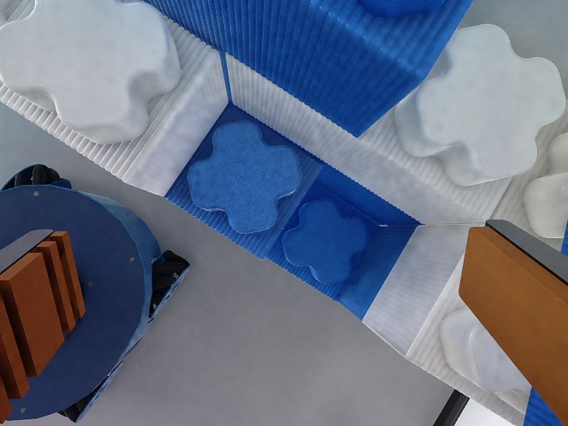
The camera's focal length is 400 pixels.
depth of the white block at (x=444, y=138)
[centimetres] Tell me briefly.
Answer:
33.4 centimetres from the camera.
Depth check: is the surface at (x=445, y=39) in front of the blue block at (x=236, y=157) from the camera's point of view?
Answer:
yes
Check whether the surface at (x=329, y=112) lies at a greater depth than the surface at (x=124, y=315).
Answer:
no
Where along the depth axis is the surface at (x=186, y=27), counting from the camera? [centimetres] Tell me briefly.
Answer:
The camera is 37.3 centimetres from the surface at (x=186, y=27).
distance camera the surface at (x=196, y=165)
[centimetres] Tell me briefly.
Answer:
About 46.5 centimetres.
